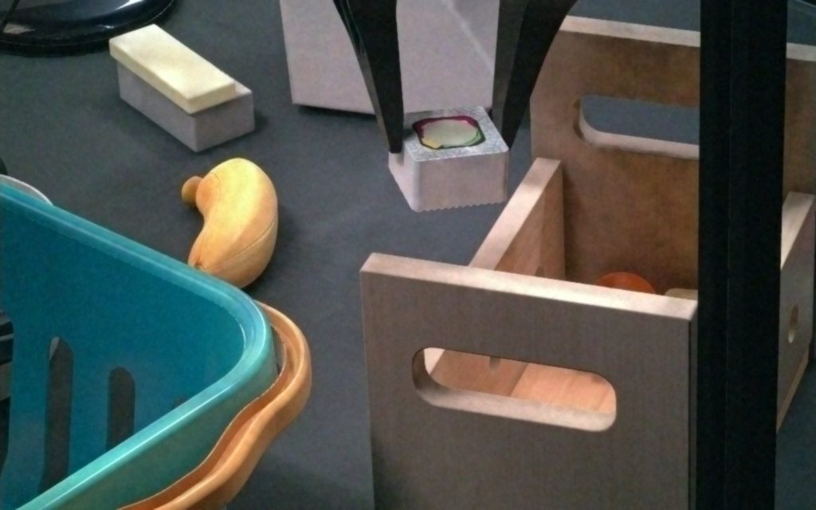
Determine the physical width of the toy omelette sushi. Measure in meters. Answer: Edge to edge, the toy omelette sushi spans 0.04 m.
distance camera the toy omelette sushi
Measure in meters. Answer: The camera sees the toy omelette sushi at a depth of 1.43 m.
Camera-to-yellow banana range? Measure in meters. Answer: Looking through the camera, the yellow banana is about 1.32 m away.
